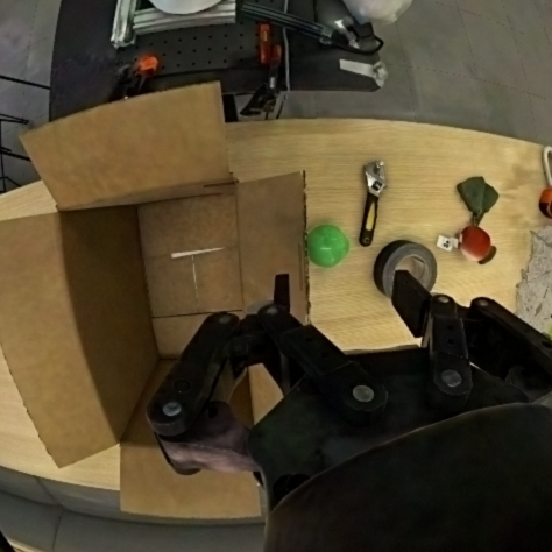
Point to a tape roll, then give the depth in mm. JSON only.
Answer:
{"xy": [388, 269], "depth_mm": 546}

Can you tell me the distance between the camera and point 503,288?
638 millimetres

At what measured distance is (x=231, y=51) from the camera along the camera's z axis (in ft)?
1.267

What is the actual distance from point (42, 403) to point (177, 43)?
1.830ft

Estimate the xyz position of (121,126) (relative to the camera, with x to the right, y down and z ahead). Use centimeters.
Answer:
(-13.1, -12.5, 21.2)

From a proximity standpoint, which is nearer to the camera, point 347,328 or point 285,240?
point 285,240

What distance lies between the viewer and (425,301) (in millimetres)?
125

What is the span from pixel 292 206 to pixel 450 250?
1.747 ft

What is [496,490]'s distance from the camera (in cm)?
2.3

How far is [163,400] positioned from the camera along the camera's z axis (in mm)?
74

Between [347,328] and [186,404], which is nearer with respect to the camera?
[186,404]

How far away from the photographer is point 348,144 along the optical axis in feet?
1.740

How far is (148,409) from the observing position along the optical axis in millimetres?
71

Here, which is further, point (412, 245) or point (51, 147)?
point (412, 245)

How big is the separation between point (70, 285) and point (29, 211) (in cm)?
39.8

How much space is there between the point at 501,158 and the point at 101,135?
0.795 m

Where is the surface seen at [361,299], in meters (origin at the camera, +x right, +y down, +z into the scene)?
(0.176, 0.050, 0.608)

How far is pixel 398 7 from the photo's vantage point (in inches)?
12.91
